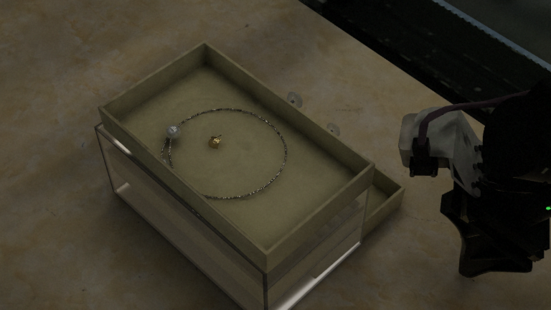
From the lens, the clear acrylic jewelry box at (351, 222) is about sixty-nine centimetres away.
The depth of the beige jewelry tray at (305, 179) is sixty-seven centimetres.
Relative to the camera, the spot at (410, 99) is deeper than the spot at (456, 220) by twenty-six centimetres.
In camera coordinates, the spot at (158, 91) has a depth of seventy-four centimetres.
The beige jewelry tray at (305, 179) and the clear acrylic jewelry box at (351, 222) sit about seven centimetres from each other.
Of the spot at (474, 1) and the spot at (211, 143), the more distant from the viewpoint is the spot at (474, 1).
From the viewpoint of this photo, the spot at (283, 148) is sixty-nine centimetres away.
